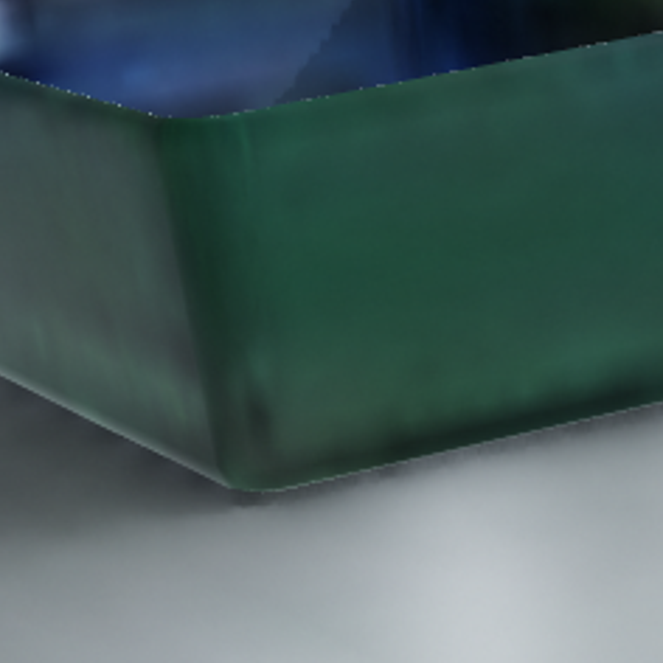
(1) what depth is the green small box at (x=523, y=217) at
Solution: It's roughly 0.344 metres from the lens.
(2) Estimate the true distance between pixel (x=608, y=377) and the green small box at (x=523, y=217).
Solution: Around 0.017 metres.
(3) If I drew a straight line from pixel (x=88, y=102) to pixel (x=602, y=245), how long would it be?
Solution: Around 0.047 metres, point to point.
